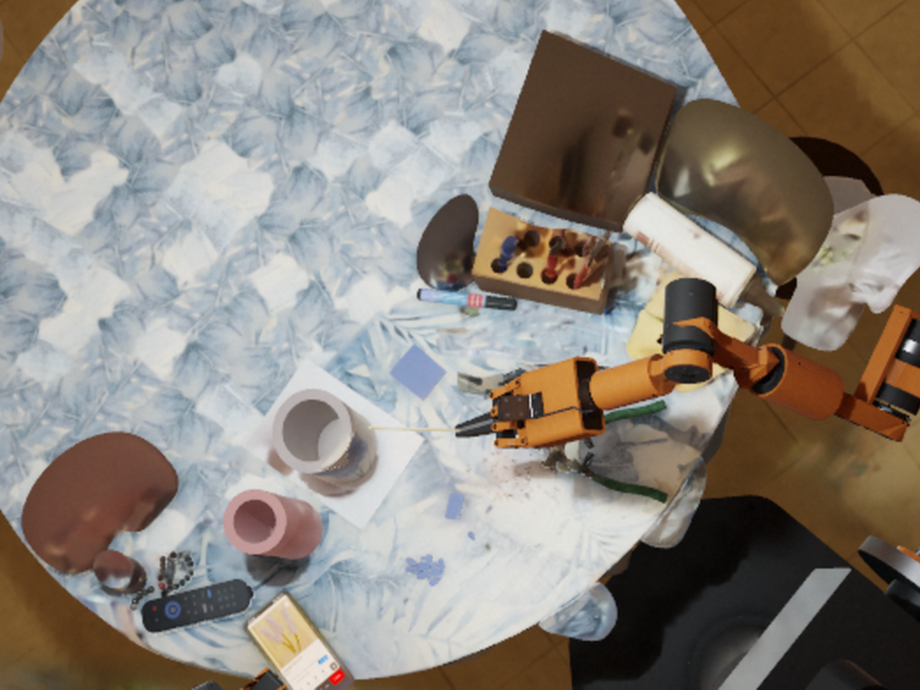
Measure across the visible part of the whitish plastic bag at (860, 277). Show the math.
True size ≈ 24.0 cm
Opposite edges: (841, 344), (885, 195)
Apparent size = √((885 − 841)² + (344 − 195)²) = 155 px
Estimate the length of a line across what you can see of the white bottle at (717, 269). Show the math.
True size ≈ 24.7 cm
Opposite edges: (633, 209), (782, 316)
Apparent size = √((782 − 633)² + (316 − 209)²) = 183 px
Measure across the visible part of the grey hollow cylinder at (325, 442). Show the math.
True size ≈ 9.7 cm
Opposite edges: (314, 475), (341, 401)
Apparent size = √((341 − 314)² + (475 − 401)²) = 79 px
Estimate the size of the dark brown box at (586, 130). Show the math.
True size ≈ 23.4 cm
Opposite edges: (556, 218), (612, 59)
Apparent size = √((612 − 556)² + (218 − 59)²) = 169 px
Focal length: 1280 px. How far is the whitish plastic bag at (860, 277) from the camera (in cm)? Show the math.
Depth = focal length × true size ÷ apparent size = 1280 × 24.0 ÷ 155 = 198.2 cm
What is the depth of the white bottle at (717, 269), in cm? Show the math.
Depth = focal length × true size ÷ apparent size = 1280 × 24.7 ÷ 183 = 172.8 cm
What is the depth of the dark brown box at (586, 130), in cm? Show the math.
Depth = focal length × true size ÷ apparent size = 1280 × 23.4 ÷ 169 = 177.2 cm
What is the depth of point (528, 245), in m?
1.768
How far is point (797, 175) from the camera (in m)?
1.753
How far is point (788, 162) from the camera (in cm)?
175.8
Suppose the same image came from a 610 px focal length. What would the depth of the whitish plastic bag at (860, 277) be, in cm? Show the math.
Depth = focal length × true size ÷ apparent size = 610 × 24.0 ÷ 155 = 94.5 cm
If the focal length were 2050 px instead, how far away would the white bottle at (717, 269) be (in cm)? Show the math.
Depth = focal length × true size ÷ apparent size = 2050 × 24.7 ÷ 183 = 276.7 cm
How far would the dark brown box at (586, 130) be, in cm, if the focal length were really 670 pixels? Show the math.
Depth = focal length × true size ÷ apparent size = 670 × 23.4 ÷ 169 = 92.8 cm
